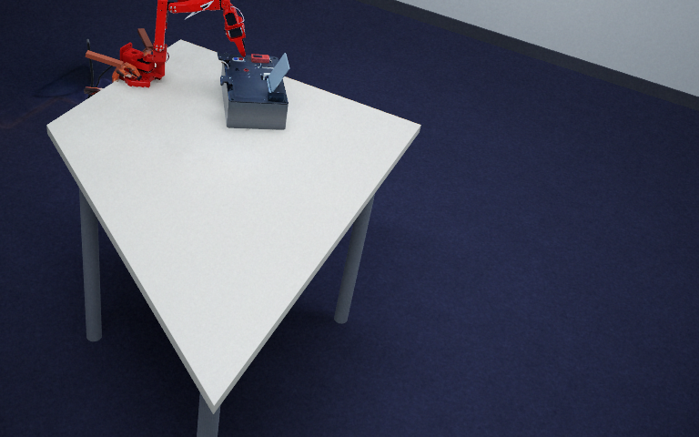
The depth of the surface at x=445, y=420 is two hundred forty-four centimetres.
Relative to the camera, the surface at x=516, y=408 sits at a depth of two hundred fifty-two centimetres.
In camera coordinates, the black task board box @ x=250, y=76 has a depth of two hundred twenty-two centimetres.
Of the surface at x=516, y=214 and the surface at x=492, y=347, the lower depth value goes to the surface at x=492, y=347.
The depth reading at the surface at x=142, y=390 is two hundred thirty-five centimetres.
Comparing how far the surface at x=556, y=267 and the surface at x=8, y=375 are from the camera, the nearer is the surface at x=8, y=375.
